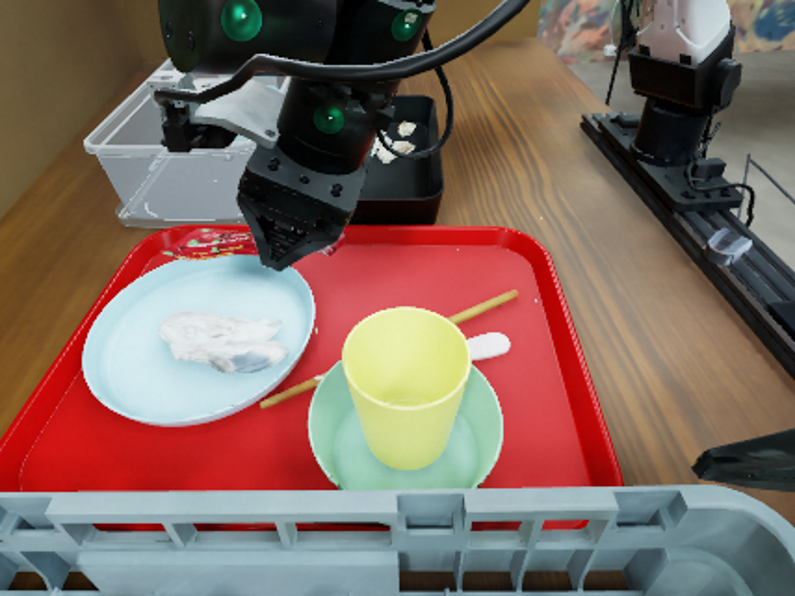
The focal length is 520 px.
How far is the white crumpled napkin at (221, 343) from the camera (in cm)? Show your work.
Actual size ≈ 10.6 cm
Endpoints: (160, 337), (289, 350)
Size in pixels = sqrt((289 - 160)^2 + (350 - 337)^2) = 130 px
Distance = focal length * actual size / size in pixels = 520 * 10.6 / 130 = 42.4 cm
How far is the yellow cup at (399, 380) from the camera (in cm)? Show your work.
Actual size ≈ 9.7 cm
Endpoints: (375, 454), (423, 310)
Size in pixels = sqrt((423 - 375)^2 + (454 - 310)^2) = 152 px
Distance = focal length * actual size / size in pixels = 520 * 9.7 / 152 = 33.2 cm
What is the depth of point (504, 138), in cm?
71.6
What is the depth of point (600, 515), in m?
0.23
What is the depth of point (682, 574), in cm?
25.2
